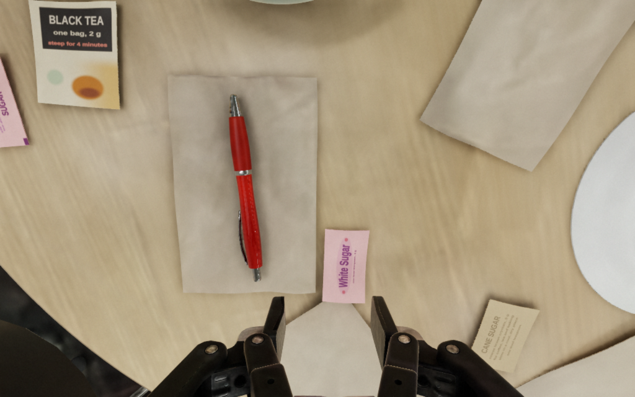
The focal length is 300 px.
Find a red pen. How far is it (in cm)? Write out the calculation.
Location: (250, 257)
Opposite edges: (232, 94), (255, 281)
Size in pixels = √((255 − 232)² + (281 − 94)²) = 188 px
Real size ≈ 13.7 cm
Distance = focal length × real size / size in pixels = 300 × 13.7 / 188 = 21.9 cm
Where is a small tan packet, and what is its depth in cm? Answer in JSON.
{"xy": [496, 331], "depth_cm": 25.2}
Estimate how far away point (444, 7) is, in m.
0.208
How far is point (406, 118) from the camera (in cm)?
22.2
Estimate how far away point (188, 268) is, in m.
0.240
